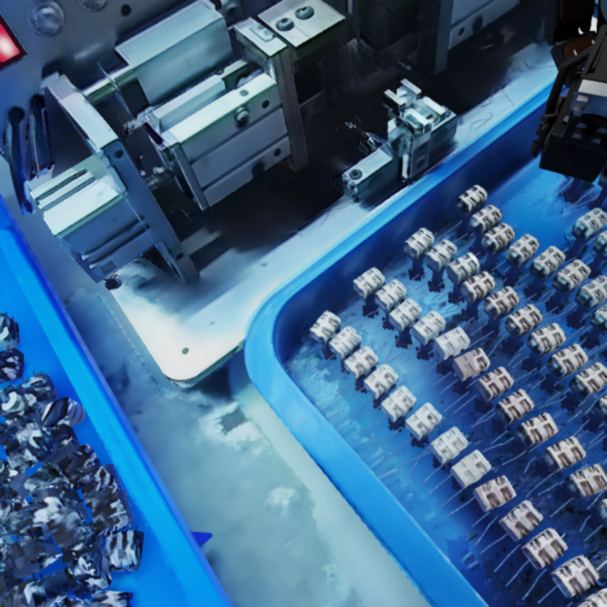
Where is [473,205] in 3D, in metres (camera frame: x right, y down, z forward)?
(0.116, -0.067, 0.370)

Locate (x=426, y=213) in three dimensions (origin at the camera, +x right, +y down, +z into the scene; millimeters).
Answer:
(86, -62, 379)

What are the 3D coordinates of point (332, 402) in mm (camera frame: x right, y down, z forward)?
(19, 67, 365)

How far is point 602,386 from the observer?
0.302 metres

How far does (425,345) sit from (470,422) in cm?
5.8

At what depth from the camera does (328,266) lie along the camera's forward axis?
0.343m

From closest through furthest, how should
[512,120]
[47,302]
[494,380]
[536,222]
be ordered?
[494,380]
[47,302]
[512,120]
[536,222]

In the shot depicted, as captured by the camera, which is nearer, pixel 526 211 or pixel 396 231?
pixel 396 231

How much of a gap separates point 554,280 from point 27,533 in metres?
0.366

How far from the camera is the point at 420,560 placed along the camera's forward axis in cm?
25.6

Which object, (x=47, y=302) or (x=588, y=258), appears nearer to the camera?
(x=47, y=302)

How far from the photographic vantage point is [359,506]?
27.2 centimetres

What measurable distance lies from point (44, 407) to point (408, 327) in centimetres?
25.1

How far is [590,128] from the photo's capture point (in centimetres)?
20.7

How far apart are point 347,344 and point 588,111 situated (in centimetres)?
18.3

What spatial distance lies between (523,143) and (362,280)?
171 millimetres

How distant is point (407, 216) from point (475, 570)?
0.713ft

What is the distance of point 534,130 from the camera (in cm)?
40.2

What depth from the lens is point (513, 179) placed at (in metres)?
0.431

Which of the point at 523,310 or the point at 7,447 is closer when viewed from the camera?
the point at 523,310

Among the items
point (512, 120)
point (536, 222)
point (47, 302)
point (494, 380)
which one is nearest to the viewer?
point (494, 380)

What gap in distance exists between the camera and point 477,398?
349 mm

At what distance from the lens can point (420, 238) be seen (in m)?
0.361
